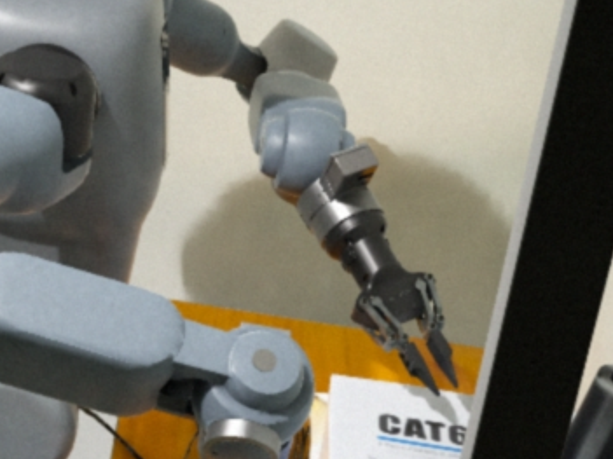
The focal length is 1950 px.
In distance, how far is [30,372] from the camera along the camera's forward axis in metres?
1.461

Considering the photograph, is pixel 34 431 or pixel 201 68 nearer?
pixel 34 431

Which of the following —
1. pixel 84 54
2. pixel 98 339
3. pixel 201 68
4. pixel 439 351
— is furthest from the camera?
pixel 201 68

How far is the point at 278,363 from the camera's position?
1.458 m

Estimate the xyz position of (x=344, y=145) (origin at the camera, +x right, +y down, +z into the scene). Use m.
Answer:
(0.040, -0.087, 2.034)

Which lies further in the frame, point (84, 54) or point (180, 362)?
point (84, 54)

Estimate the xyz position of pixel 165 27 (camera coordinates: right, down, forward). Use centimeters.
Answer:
(-14.0, -20.0, 193.3)

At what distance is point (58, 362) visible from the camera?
144.1cm

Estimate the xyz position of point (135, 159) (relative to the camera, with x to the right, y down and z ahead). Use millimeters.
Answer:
(-166, -68, 1891)

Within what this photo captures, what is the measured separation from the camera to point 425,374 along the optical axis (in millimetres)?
1931

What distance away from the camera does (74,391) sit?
1474 millimetres

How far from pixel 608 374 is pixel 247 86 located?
28.68 inches

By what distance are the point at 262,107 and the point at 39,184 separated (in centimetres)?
47.9

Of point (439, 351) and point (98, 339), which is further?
point (439, 351)

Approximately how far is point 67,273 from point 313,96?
29.14 inches

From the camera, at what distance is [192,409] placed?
1497 mm

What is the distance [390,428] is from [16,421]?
1.242 ft

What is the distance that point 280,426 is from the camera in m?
1.461

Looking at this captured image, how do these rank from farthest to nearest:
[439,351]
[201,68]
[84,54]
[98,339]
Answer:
[201,68] > [439,351] > [84,54] > [98,339]

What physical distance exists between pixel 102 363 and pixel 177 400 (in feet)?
0.239

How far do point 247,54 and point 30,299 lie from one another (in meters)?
0.949

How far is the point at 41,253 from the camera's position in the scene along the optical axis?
6.360 feet

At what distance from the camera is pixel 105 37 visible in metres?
1.816
